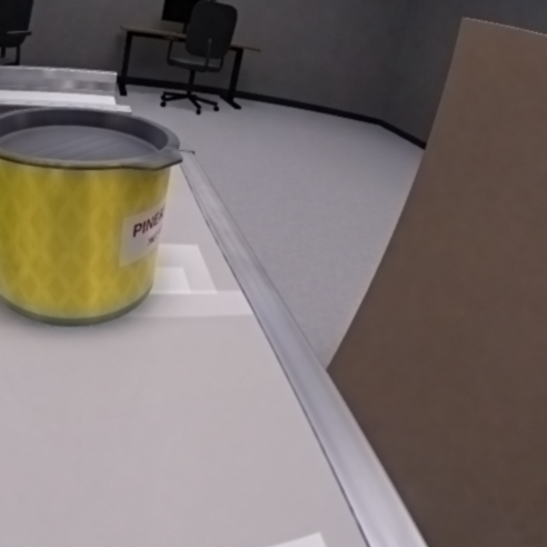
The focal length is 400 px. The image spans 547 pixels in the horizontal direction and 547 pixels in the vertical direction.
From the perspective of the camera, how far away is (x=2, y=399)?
85 millimetres

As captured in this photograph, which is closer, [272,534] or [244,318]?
[272,534]

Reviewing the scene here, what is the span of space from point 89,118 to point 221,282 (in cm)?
8.4

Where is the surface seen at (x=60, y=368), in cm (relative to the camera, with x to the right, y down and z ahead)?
(-5.9, 2.9, 10.1)

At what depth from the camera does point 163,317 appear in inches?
5.25

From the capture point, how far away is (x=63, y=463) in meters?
0.080

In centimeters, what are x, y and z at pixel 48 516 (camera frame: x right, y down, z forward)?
(-4.5, 5.6, 6.7)

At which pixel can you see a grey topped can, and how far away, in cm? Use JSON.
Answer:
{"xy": [45, 231], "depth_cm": 9.4}

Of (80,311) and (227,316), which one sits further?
(227,316)

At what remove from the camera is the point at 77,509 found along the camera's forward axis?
0.235 ft

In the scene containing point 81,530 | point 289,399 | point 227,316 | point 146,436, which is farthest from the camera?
point 227,316

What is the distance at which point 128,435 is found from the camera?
9.3cm

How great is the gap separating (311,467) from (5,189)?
0.112 m

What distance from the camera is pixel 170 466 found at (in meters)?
0.090

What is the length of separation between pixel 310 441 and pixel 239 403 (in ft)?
0.078

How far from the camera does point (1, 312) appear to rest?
0.355ft

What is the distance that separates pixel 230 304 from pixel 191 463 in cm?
6.9

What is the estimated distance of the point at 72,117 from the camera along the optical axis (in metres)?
0.130
